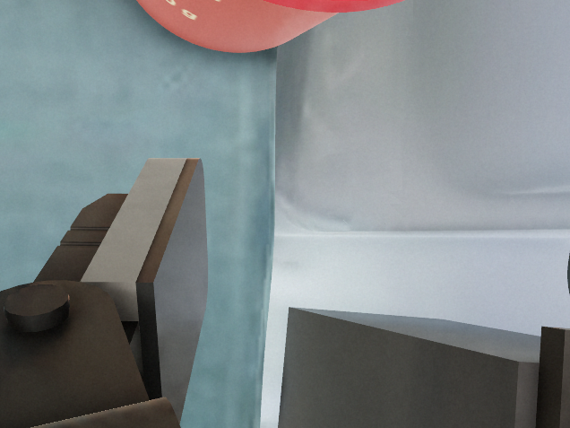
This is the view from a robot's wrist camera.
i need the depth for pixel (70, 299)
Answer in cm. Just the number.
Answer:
6.5
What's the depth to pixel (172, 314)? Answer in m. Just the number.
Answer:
0.080
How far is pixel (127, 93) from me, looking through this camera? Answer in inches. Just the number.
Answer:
10.9
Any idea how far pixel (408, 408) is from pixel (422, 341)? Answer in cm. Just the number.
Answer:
3.8
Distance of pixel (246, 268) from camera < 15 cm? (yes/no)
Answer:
No.
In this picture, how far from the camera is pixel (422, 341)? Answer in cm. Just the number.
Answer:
40.4
